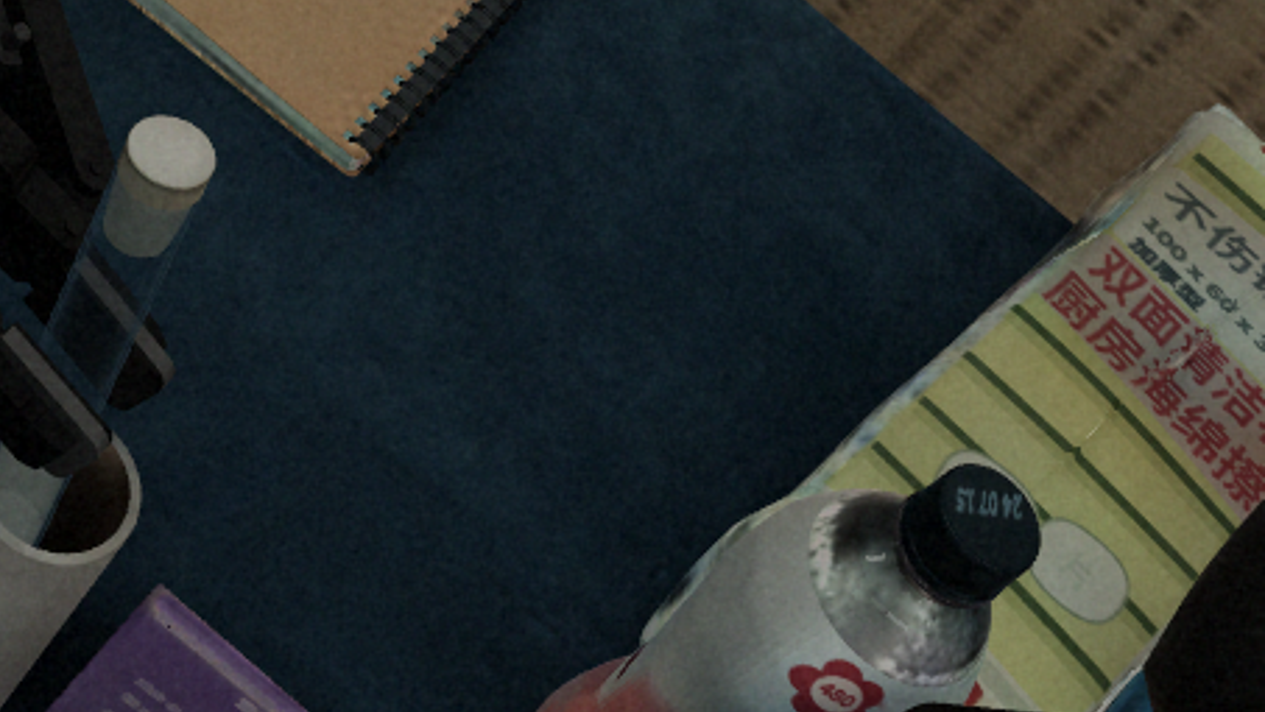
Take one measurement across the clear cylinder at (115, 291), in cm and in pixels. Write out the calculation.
True size ~ 2.0 cm
Endpoints: (70, 271), (150, 307)
Apparent size = sqrt((150 - 70)**2 + (307 - 271)**2) = 88 px
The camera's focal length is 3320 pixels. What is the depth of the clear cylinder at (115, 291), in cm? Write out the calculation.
Distance from the camera = focal length * true size / apparent size = 3320 * 2.0 / 88 = 75.5 cm
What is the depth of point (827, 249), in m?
1.14
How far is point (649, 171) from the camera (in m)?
1.12
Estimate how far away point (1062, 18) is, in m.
1.62
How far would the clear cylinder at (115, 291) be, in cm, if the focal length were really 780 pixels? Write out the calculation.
Distance from the camera = focal length * true size / apparent size = 780 * 2.0 / 88 = 17.7 cm
